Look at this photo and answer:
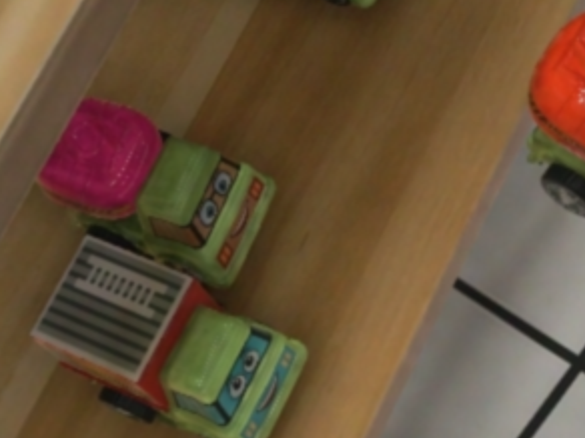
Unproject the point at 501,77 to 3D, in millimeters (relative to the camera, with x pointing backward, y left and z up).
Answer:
(-359, -51, 35)

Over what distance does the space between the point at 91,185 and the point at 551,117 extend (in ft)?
0.373

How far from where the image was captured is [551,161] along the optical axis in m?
0.290

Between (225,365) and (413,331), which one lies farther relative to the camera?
(413,331)

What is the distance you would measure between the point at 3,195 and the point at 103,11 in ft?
0.086

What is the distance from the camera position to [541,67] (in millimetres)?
274

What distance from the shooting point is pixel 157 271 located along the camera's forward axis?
0.320 m

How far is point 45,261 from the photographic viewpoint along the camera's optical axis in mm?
371

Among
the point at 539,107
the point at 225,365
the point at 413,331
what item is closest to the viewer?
the point at 539,107

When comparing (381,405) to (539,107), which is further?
(381,405)

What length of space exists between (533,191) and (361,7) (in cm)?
17.0

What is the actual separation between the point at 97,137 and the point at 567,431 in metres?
0.216

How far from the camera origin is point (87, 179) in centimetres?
33.7

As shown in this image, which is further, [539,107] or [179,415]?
[179,415]

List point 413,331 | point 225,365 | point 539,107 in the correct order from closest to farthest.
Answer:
point 539,107, point 225,365, point 413,331

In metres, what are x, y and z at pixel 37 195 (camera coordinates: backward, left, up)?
(-0.380, 0.065, 0.006)

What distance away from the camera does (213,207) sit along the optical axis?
0.339m

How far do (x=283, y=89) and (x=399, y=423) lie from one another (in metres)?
0.166

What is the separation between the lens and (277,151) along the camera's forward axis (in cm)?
36.7

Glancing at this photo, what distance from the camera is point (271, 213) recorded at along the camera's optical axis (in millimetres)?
360

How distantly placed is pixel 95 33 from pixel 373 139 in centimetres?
18.1

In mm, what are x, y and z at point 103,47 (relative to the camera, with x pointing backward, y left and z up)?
(-188, 24, 22)

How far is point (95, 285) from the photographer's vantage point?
12.69 inches
